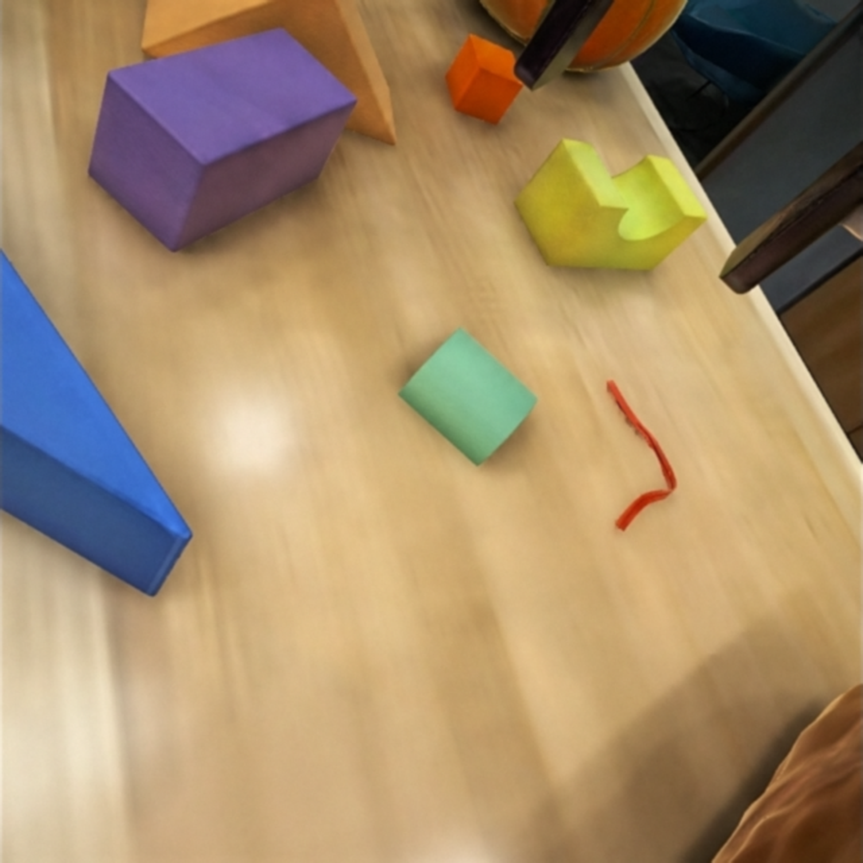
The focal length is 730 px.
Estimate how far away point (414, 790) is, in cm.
17.8
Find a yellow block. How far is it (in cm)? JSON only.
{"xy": [606, 235], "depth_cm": 31.6}
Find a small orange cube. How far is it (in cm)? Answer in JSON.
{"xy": [491, 76], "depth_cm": 33.6}
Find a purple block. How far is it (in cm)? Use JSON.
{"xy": [175, 138], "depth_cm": 19.7}
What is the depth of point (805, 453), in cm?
34.9
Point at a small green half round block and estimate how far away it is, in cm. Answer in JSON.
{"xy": [490, 411], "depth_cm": 23.5}
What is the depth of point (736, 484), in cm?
30.9
